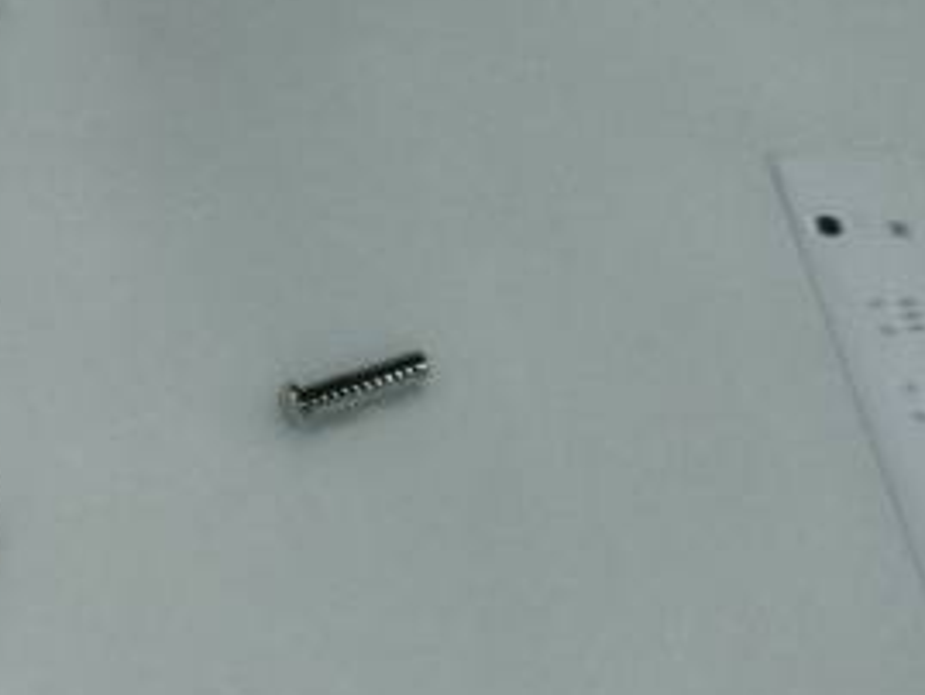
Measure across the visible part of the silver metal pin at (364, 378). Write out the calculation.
Actual size: about 5.9 cm
Edge pixels: (282, 410), (422, 356)
Size in the image = sqrt((422 - 282)^2 + (410 - 356)^2) = 150 px
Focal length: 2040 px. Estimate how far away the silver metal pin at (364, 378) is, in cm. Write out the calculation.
Distance from the camera = focal length * actual size / size in the image = 2040 * 5.9 / 150 = 80.2 cm
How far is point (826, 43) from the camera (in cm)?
94.4
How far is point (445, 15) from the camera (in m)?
0.903
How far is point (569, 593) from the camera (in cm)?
73.9
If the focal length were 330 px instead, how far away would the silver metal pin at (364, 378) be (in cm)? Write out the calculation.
Distance from the camera = focal length * actual size / size in the image = 330 * 5.9 / 150 = 13.0 cm
